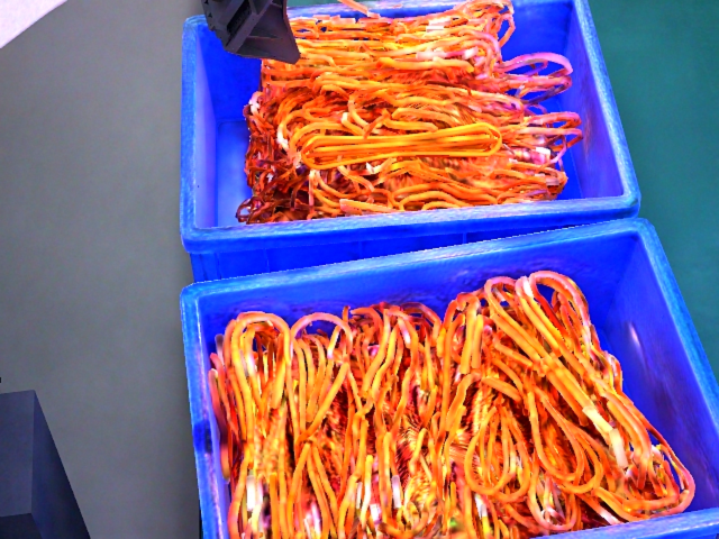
- d_depth(the point at (2,332), the point at (30,11)): 1.22 m
- distant one of the point at (467,271), the point at (3,61): the point at (3,61)
- the hank @ (428,172) depth from viewpoint: 1.39 m
- range to the point at (325,462): 1.22 m
- the point at (467,271) ↔ the point at (3,61) distance: 1.73 m
